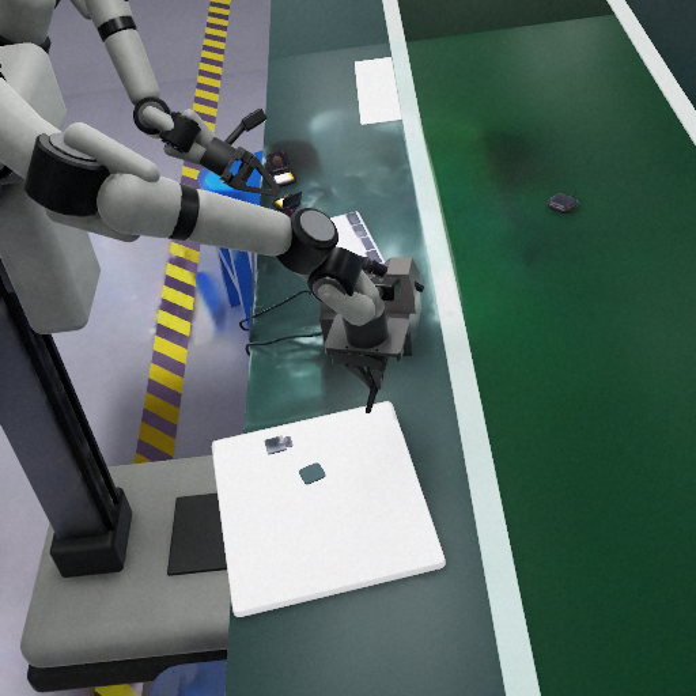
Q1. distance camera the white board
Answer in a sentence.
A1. I'd estimate 4.2 feet.

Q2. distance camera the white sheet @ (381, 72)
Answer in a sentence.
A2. I'd estimate 7.4 feet.

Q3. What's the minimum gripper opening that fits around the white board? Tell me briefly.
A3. Looks like 0.9 feet.

